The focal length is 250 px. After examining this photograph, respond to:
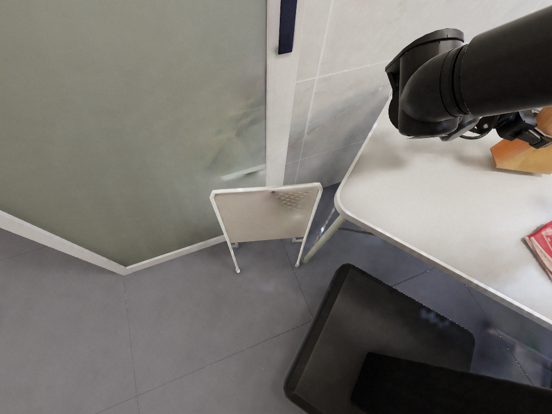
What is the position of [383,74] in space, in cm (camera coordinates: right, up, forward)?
(37.4, 45.8, 86.2)

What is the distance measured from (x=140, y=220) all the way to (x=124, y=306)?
0.56 m

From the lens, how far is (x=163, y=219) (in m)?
0.93

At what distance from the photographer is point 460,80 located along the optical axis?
0.26 metres

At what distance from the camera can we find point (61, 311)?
1.15 metres

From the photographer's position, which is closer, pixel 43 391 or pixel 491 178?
pixel 491 178

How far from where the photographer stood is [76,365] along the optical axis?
106.0cm

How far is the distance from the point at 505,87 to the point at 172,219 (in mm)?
960

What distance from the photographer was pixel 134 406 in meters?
1.01

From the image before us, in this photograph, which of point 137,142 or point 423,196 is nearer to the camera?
point 137,142

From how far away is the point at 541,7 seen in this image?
2.834ft

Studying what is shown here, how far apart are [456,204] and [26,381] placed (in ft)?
5.64

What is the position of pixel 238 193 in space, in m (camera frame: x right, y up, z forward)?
(-0.103, 0.039, 0.692)

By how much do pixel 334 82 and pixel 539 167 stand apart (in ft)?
2.05

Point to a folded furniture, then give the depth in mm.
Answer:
[268, 221], 847 mm

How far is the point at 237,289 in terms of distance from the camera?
1.22 m

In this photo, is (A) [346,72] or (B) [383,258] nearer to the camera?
(A) [346,72]

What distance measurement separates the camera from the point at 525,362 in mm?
1133
